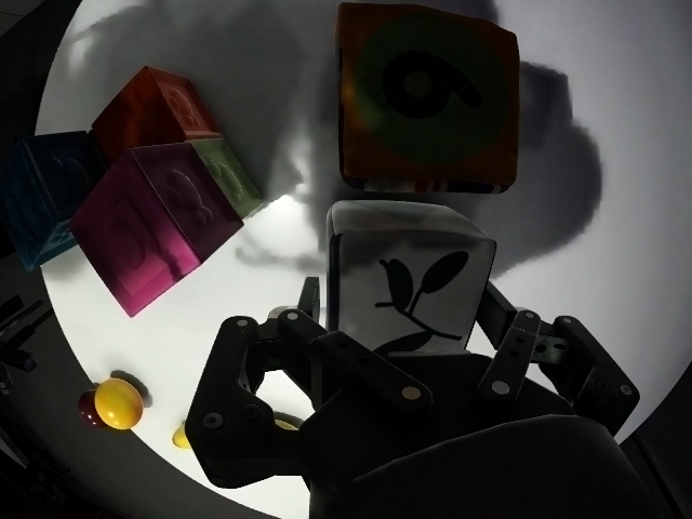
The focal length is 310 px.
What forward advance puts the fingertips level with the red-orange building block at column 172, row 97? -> ~0.4 inches
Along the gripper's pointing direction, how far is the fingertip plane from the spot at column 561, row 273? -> ~1.8 inches
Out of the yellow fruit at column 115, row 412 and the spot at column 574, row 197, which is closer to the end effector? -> the spot at column 574, row 197
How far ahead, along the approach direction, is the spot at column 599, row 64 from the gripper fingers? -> ~1.7 inches
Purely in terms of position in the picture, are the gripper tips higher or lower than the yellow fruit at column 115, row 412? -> higher
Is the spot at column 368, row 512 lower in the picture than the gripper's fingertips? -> yes
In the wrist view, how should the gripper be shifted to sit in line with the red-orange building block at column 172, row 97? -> 5.1 inches to the left / 4.4 inches up
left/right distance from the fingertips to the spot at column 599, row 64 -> 6.9 inches to the right
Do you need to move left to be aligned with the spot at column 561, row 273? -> no
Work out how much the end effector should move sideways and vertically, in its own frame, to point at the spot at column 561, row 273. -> 6.2 inches to the right / 0.6 inches down
